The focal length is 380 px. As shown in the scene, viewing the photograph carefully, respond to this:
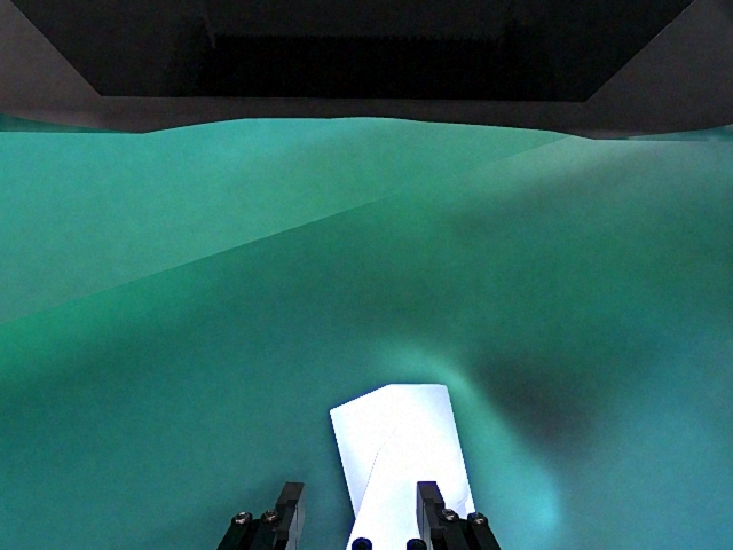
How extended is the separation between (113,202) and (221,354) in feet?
0.468

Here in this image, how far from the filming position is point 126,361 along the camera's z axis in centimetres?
20.7

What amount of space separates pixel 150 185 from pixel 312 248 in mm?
129

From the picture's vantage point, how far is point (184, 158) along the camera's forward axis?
0.286 m

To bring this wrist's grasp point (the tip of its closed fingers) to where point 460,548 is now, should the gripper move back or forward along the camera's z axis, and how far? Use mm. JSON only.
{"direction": "back", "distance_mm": 44}

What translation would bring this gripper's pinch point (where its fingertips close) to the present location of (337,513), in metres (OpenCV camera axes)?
(-0.011, 0.013, 0.011)

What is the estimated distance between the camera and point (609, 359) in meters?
0.217

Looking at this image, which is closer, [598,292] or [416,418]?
[416,418]

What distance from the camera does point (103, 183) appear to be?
271 millimetres

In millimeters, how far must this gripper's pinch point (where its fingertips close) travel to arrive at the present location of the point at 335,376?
62

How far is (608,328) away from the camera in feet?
0.743

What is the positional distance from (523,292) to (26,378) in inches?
11.09

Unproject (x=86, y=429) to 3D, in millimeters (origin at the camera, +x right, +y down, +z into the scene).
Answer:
(-138, 76, 189)

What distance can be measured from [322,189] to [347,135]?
0.199 feet

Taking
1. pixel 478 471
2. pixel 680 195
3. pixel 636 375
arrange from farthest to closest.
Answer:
pixel 680 195 → pixel 636 375 → pixel 478 471

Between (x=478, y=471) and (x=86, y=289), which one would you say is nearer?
(x=478, y=471)

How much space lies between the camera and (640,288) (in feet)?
0.792

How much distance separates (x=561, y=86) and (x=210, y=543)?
210mm

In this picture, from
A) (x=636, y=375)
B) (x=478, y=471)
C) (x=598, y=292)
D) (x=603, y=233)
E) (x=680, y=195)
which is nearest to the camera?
(x=478, y=471)

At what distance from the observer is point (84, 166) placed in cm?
27.8

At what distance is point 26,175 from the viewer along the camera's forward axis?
10.70 inches

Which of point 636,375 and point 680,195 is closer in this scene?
point 636,375

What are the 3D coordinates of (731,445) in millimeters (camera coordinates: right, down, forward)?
(187, 87, 195)

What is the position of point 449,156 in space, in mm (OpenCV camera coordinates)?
(65, -92, 297)

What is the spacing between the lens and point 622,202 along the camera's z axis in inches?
10.96

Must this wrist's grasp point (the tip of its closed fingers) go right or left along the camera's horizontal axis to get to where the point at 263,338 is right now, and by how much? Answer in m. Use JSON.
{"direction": "left", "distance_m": 0.056}

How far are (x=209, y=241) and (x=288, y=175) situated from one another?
75 mm
